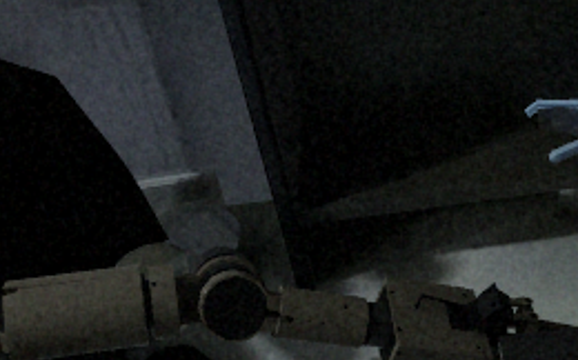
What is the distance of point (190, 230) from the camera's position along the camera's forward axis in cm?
123.8

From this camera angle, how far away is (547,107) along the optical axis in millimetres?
1098

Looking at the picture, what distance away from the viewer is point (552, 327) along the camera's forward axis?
0.852 metres

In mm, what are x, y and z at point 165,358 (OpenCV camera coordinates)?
(-140, 203, 1088)

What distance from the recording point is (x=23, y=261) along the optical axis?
1.212 meters

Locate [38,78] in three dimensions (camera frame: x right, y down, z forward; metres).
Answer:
(-0.274, -0.110, 1.055)

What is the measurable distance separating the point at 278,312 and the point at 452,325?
0.472 ft

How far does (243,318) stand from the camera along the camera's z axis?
2.579ft

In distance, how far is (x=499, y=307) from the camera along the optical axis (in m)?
0.792

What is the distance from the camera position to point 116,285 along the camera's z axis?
0.795 m

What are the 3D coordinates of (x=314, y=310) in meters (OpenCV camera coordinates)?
(0.020, 0.106, 0.785)

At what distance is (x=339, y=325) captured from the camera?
0.788 meters

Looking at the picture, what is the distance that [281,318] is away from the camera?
2.590 feet
